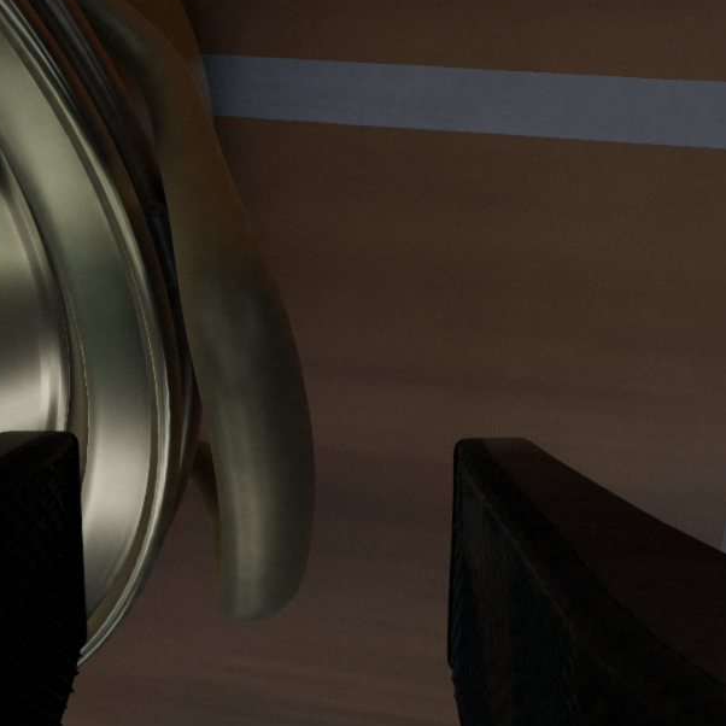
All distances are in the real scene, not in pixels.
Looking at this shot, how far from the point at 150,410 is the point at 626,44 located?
95 millimetres

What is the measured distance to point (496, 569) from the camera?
0.246ft

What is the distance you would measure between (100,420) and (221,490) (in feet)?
0.108

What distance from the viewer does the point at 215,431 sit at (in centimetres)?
9.9

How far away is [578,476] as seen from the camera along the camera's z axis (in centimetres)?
7.6

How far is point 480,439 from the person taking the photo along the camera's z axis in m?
0.090

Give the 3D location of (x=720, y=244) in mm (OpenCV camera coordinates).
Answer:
(62, -21, 181)

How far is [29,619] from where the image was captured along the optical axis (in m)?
0.084

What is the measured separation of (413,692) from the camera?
26.6 centimetres

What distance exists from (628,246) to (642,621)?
0.474ft

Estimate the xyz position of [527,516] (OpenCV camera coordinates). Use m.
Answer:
(0.010, 0.009, 0.067)

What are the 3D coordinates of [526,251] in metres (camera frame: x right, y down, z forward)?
(0.030, -0.020, 0.189)

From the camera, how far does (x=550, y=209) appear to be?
0.601 ft

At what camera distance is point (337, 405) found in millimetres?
219

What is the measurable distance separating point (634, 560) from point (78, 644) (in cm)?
5.8

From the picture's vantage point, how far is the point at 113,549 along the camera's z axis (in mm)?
144
